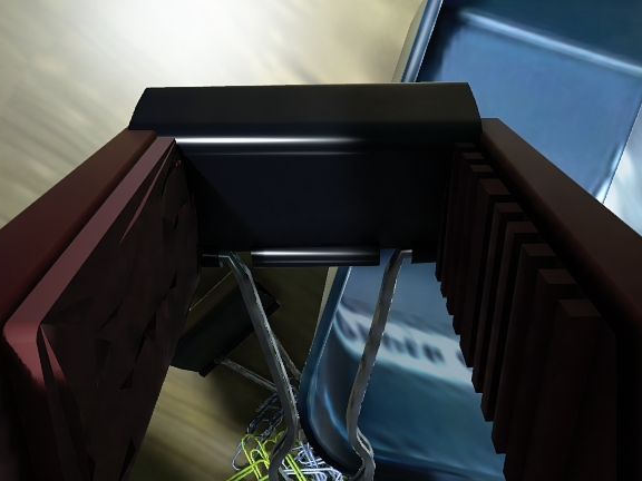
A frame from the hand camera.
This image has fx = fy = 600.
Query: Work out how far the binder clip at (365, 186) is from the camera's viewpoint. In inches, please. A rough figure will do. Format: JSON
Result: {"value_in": 3}
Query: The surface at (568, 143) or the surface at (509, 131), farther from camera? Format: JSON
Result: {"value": "surface at (568, 143)"}
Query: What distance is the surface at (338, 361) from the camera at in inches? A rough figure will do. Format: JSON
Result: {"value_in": 7}
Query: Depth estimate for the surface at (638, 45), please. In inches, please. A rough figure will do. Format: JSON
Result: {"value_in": 7}
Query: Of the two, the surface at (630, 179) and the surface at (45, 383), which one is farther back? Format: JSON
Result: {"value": "surface at (630, 179)"}
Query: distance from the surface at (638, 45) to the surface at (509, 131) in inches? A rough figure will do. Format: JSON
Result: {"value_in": 6}
